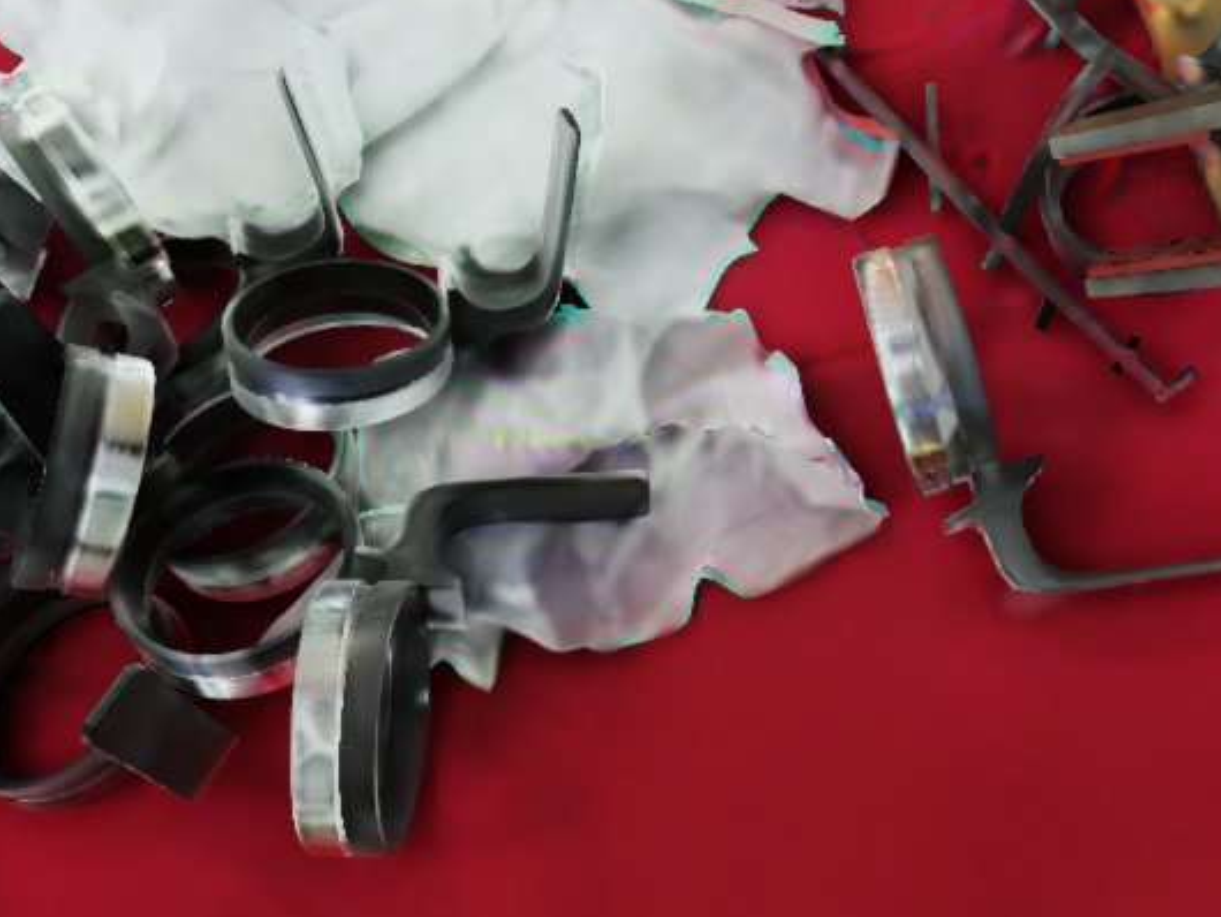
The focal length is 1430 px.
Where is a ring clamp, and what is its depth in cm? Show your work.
Location: (51, 167)
Edge pixels: (6, 101), (174, 365)
Size in pixels = sqrt((174 - 6)^2 + (365 - 101)^2) = 313 px
True size: about 9.8 cm
Depth = focal length * true size / size in pixels = 1430 * 9.8 / 313 = 44.8 cm
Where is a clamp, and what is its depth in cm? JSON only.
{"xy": [349, 754], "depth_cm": 34.5}
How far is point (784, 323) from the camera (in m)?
0.470
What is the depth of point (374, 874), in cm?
39.5
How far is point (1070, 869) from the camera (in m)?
0.360
